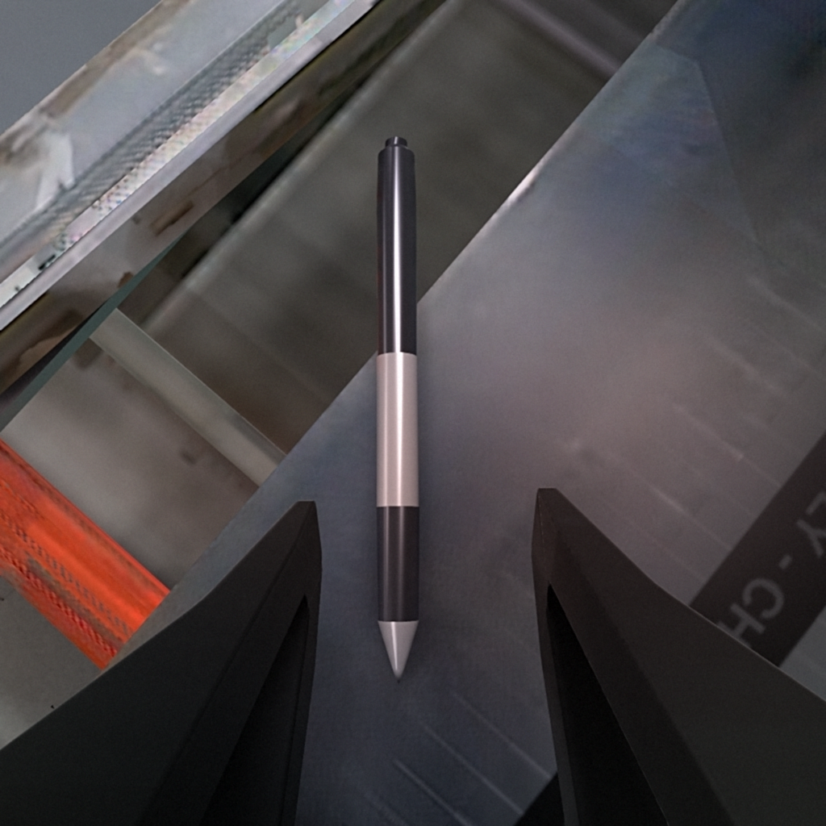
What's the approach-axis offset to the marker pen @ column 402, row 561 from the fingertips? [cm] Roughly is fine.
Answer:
approx. 4cm
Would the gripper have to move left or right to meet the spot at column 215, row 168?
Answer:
left
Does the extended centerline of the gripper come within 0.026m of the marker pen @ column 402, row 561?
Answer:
no
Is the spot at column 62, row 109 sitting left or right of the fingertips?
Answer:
left
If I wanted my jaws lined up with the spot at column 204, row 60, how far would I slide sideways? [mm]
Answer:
55mm to the left
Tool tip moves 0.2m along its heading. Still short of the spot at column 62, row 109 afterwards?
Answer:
no
